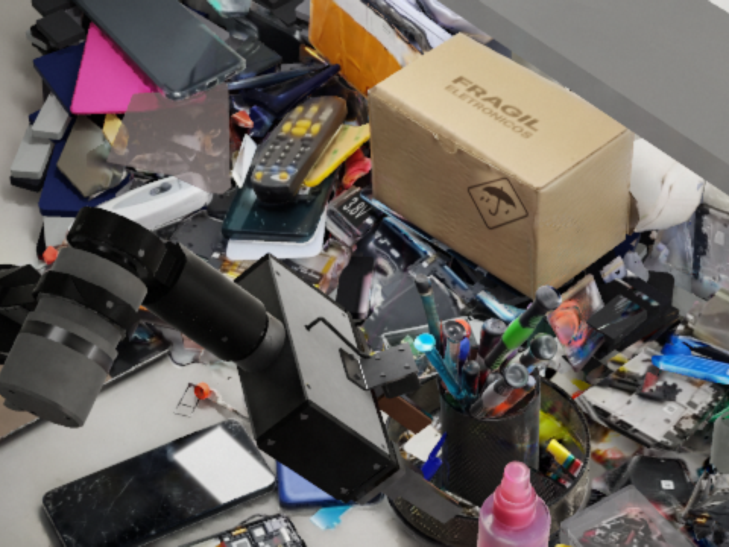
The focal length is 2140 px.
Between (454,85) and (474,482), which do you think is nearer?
(474,482)

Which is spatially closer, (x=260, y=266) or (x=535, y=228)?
(x=260, y=266)

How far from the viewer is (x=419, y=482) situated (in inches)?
53.57

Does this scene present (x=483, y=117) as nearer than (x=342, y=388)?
No

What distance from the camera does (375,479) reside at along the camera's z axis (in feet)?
4.307

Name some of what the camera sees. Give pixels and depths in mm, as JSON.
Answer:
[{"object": "brown cardboard box", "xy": [553, 193], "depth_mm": 1554}, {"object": "translucent square sheet", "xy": [163, 135], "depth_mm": 1750}, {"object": "black phone", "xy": [227, 476], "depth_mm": 1572}, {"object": "grey-beige angular plate", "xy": [79, 155], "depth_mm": 1786}, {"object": "yellow flat strip", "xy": [354, 137], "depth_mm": 1771}]

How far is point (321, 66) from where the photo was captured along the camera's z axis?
1.846 m

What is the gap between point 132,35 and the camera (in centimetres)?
183.1

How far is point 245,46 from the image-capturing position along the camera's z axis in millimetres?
1876

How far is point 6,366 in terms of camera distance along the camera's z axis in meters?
1.199

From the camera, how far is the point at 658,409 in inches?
61.91

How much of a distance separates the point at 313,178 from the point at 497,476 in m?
0.332

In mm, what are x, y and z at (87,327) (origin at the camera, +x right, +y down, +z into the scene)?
(-155, 30, 1200)

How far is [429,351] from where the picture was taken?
1.427 metres

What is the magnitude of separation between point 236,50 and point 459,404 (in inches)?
19.90

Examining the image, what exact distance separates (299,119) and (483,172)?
246 millimetres

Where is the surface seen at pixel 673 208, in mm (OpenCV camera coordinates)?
(242, -51, 1674)

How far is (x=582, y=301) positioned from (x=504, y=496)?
259 millimetres
